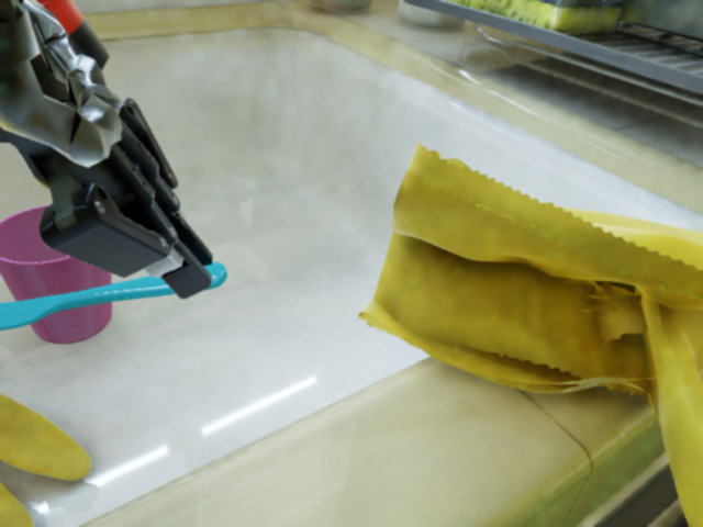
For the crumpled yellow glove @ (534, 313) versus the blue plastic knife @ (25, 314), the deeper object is the blue plastic knife.
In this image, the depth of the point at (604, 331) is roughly 6.6 inches.
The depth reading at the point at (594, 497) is 7.0 inches.
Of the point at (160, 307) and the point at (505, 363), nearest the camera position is the point at (505, 363).
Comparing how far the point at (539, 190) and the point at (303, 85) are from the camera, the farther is the point at (303, 85).
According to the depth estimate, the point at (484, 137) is 17.5 inches from the camera.
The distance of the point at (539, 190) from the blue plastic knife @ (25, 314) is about 13.8 inches.
